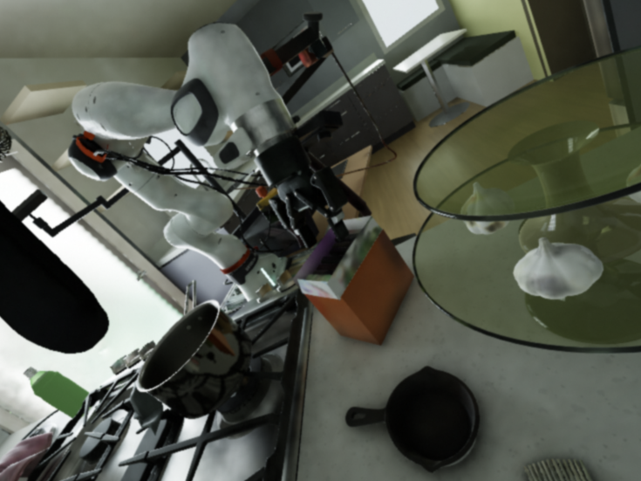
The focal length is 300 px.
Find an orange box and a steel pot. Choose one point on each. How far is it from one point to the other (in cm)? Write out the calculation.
Orange box: pixel (371, 301), depth: about 43.5 cm
Steel pot: pixel (186, 384), depth: about 43.8 cm
Offset in the image plane: about 29.4 cm
Depth offset = 43.8 - 43.5 = 0.3 cm
Total distance = sqrt(offset in the image plane^2 + depth offset^2) = sqrt(29.4^2 + 0.3^2) = 29.4 cm
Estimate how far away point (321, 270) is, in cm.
47.0
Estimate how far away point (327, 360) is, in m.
0.481
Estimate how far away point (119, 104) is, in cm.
55.5
